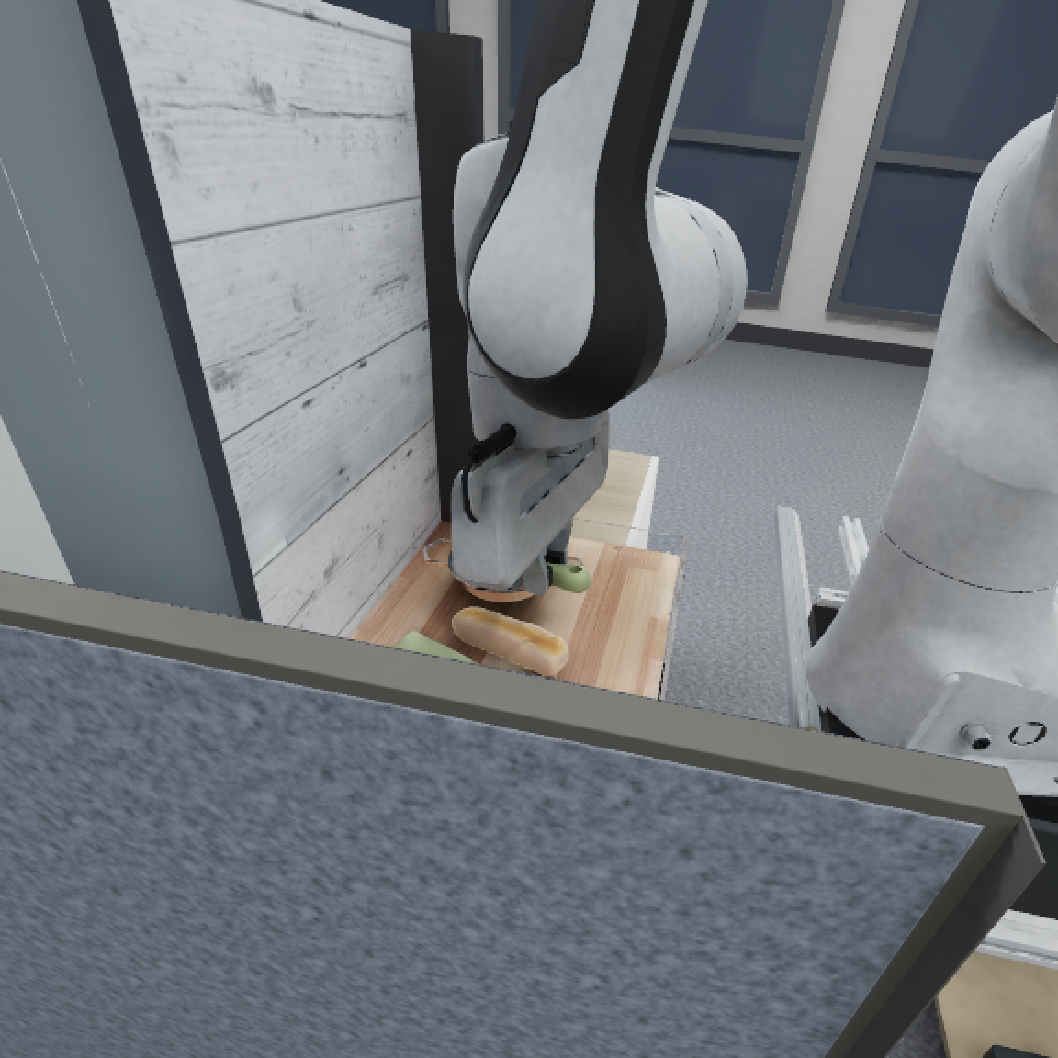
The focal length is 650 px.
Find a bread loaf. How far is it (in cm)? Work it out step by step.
Position in the image: (469, 629)
Opposite edges: (455, 615), (565, 661)
Apparent size = √((565 − 455)² + (661 − 615)²) = 119 px
True size ≈ 9.8 cm
Distance from the camera = focal length × true size / apparent size = 650 × 9.8 / 119 = 53.5 cm
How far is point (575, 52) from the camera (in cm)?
24.0
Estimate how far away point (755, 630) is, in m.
1.50
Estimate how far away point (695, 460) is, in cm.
225.1
